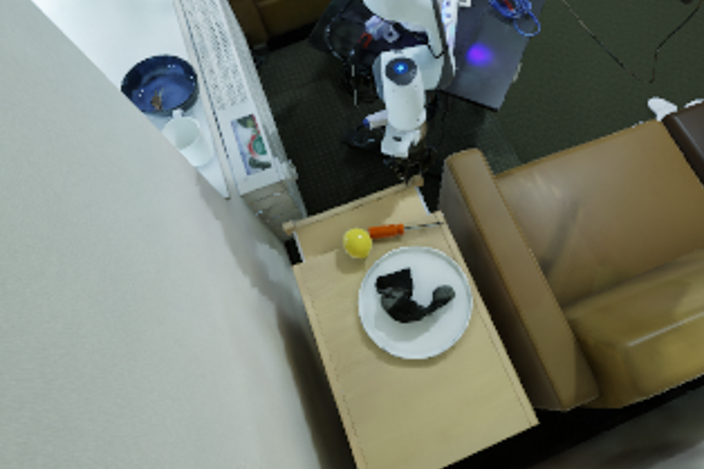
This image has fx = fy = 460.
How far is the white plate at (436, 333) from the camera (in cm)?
107.6
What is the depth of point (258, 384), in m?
0.86
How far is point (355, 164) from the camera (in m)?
2.02
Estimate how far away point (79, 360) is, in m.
0.41
